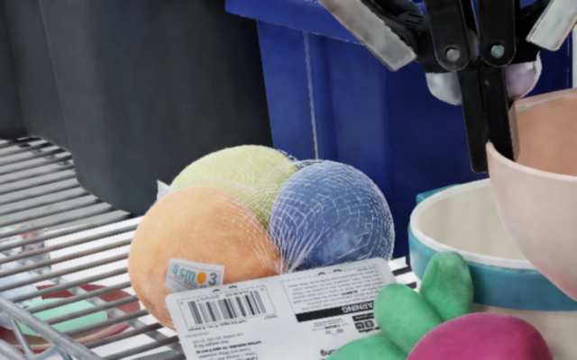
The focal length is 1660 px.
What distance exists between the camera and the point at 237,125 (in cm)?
91.0

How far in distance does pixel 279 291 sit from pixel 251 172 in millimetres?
107

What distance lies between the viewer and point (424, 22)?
1.918 feet

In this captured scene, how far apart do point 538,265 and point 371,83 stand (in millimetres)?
233

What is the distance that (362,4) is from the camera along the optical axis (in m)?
0.570

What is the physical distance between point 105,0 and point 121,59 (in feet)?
0.109

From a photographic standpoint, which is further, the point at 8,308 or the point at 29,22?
the point at 29,22

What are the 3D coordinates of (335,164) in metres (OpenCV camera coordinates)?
(0.022, -0.007, 0.786)

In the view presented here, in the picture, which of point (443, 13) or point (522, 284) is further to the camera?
point (522, 284)

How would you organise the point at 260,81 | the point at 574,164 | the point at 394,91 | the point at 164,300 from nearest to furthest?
the point at 574,164, the point at 164,300, the point at 394,91, the point at 260,81

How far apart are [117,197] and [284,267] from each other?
0.218 m

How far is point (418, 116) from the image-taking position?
2.604ft

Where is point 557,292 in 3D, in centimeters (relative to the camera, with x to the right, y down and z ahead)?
(10.5, 4.4, 65.0)

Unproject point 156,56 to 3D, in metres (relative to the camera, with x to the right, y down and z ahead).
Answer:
(-0.070, -0.066, 0.888)

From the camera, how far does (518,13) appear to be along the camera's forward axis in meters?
0.579

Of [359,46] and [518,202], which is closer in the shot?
[518,202]

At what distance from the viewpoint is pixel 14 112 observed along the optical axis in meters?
1.104

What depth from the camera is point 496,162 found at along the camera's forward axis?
22.32 inches

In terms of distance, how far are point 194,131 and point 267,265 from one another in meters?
0.186

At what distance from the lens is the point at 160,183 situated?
807 millimetres

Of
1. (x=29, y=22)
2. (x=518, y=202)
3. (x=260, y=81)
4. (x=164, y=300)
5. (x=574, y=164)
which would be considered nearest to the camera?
(x=518, y=202)

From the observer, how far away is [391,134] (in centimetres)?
78.8

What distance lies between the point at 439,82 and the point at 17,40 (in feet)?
1.792
